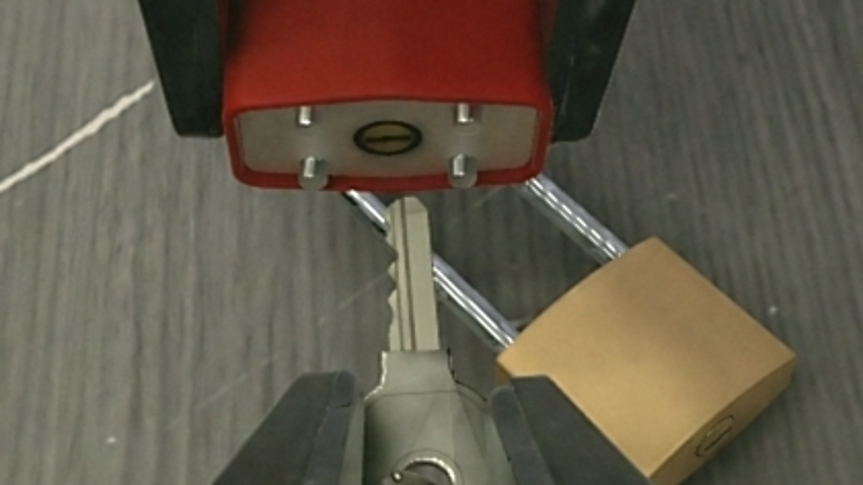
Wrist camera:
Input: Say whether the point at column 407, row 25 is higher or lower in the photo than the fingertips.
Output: Higher.
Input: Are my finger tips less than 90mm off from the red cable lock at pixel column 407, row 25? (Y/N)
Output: Y.
